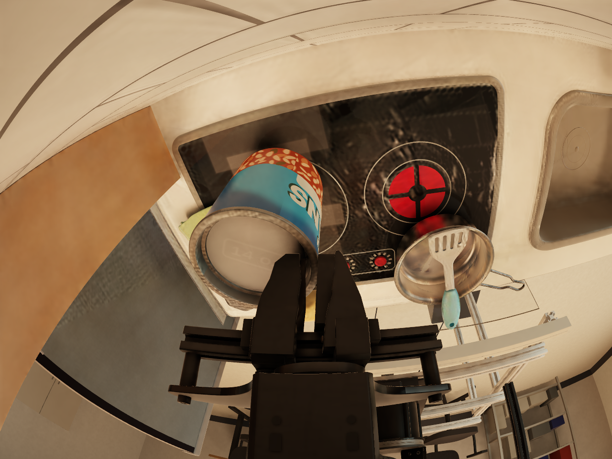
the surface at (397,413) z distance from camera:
29.3 cm
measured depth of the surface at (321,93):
18.1 cm
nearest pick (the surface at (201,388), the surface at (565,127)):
the surface at (201,388)
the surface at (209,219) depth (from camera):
11.6 cm
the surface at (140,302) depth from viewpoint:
29.5 cm
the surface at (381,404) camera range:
8.3 cm
